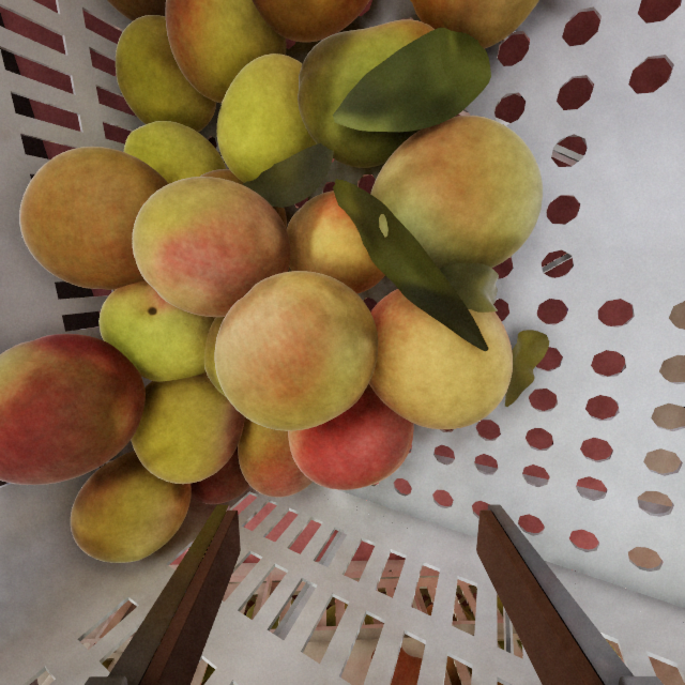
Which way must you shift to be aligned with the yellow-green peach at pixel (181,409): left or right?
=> left
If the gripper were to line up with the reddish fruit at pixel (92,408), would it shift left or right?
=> left
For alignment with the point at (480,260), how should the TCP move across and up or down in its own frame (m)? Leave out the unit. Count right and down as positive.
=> 0.041, -0.082
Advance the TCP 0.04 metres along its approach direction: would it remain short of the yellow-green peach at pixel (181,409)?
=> yep
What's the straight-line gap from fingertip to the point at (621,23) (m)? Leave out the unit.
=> 0.189
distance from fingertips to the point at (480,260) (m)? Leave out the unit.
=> 0.095
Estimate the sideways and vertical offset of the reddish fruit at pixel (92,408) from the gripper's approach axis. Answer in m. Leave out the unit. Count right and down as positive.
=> -0.101, -0.028
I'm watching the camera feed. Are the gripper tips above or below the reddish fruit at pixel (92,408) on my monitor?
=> below
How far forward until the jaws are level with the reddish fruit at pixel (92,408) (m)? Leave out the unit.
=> 0.030
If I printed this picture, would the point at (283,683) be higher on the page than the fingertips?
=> nope
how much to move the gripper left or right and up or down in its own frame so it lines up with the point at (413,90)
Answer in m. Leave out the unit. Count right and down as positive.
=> 0.017, -0.133
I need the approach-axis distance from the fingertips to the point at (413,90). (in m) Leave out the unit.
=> 0.025
